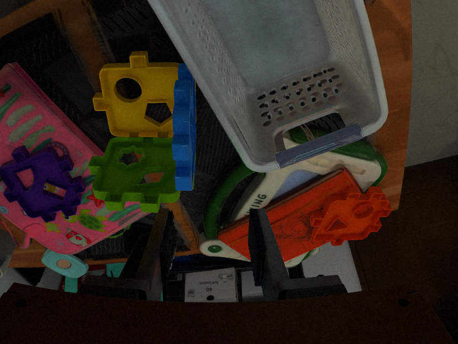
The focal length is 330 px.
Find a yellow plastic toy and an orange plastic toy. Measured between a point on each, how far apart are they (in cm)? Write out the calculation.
Yellow plastic toy: at (146, 136), depth ≈ 40.2 cm
Orange plastic toy: at (352, 231), depth ≈ 47.1 cm
Offset in the image plane ≈ 33.9 cm
Depth offset = 47.1 − 40.2 = 6.9 cm
Distance = √(offset in the image plane² + depth offset²) = √(33.9² + 6.9²) = 34.6 cm
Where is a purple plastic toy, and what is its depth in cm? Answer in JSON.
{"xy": [45, 172], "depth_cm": 40.5}
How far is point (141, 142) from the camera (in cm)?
40.5
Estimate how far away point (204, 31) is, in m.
0.282
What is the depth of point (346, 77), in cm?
30.6
